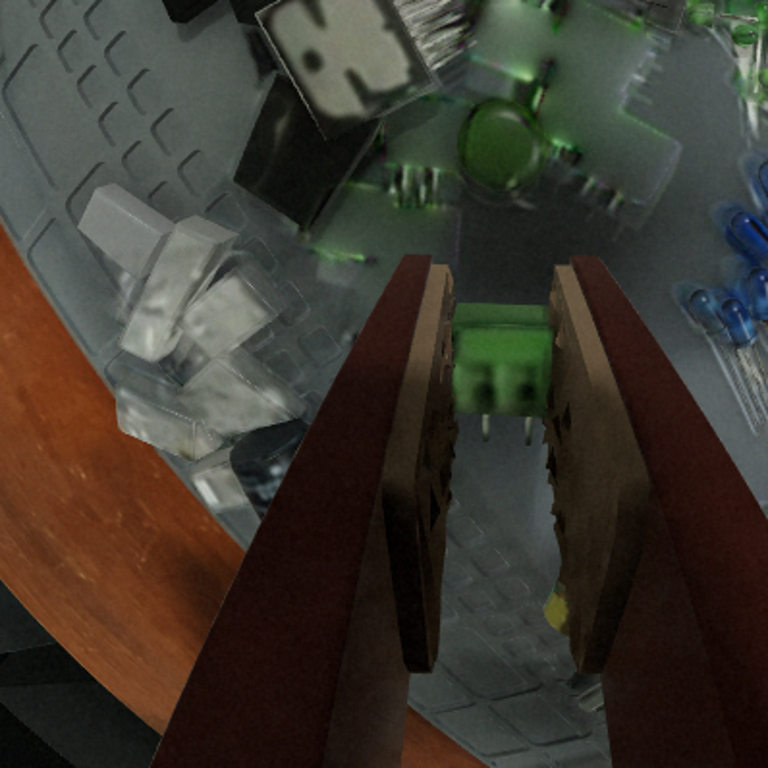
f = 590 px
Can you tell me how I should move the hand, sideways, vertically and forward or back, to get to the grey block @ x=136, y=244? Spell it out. sixty-eight millimetres to the left / five millimetres up / thirty-one millimetres forward
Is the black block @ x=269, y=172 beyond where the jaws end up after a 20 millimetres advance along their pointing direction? yes
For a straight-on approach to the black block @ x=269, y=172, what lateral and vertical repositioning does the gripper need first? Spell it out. thirty-nine millimetres to the left / seventeen millimetres up
